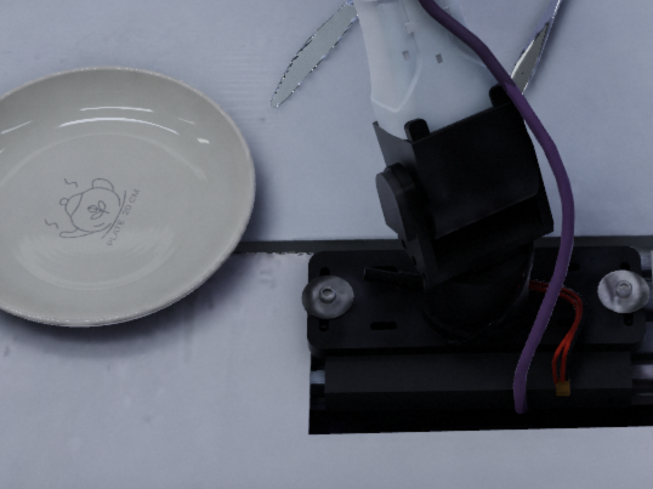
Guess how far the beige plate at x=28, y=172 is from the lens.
About 1.61m.
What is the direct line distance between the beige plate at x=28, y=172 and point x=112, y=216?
About 0.07m.
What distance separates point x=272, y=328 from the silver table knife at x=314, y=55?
About 0.21m.
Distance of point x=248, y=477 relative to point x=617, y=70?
About 0.38m.
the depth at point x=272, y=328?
About 1.53m.
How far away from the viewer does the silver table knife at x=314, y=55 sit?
About 1.65m.
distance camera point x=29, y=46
About 1.67m.
